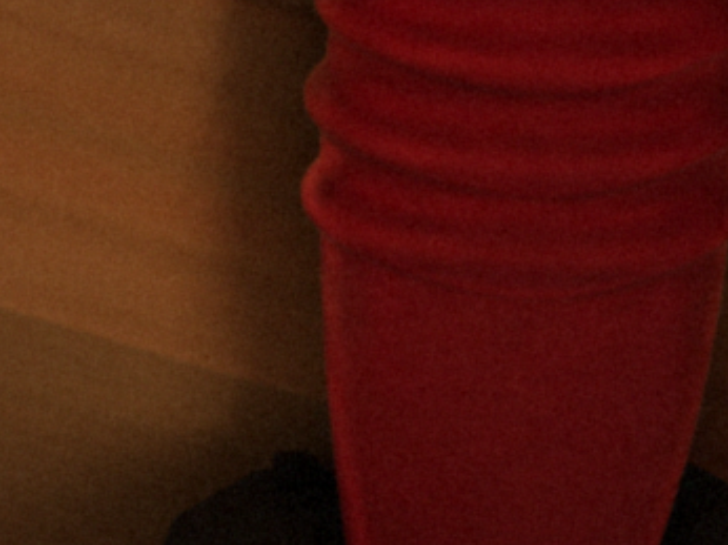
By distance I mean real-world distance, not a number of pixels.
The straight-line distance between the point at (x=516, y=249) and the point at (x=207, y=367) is 3.8 cm.
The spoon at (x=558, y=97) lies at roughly 8.0 cm from the camera.
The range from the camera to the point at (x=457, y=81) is 8.0 cm.
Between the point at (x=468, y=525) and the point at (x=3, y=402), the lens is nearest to the point at (x=468, y=525).
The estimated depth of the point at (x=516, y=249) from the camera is 8.3 cm.
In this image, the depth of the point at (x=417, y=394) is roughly 8.8 cm.
